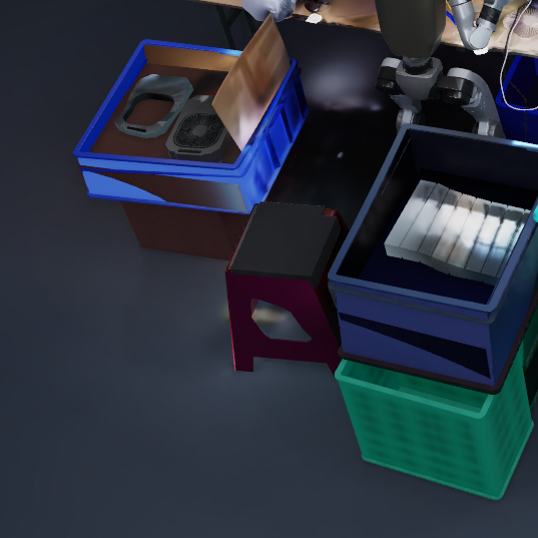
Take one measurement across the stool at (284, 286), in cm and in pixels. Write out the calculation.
Real size ~ 50.8 cm
Endpoints: (281, 358), (289, 203)
Apparent size = sqrt((289 - 281)**2 + (358 - 203)**2) = 155 px
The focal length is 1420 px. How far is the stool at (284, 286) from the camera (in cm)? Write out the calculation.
Depth = focal length * real size / apparent size = 1420 * 50.8 / 155 = 465.4 cm
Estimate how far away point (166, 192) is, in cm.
470.6
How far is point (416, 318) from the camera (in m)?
3.844
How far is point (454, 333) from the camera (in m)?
3.816
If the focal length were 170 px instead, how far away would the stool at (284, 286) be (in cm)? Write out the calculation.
Depth = focal length * real size / apparent size = 170 * 50.8 / 155 = 55.7 cm
